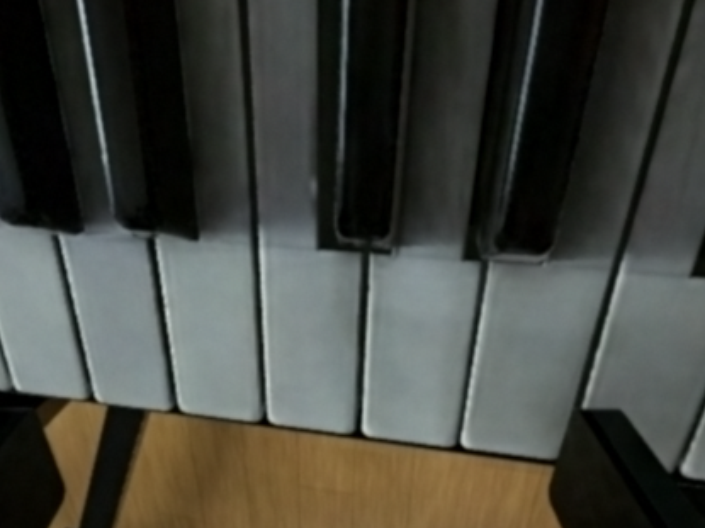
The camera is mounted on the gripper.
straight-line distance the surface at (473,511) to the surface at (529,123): 50.7 inches
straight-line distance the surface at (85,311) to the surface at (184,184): 1.8 inches
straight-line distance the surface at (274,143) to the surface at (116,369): 2.9 inches
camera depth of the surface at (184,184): 3.9 inches
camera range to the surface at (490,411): 4.4 inches
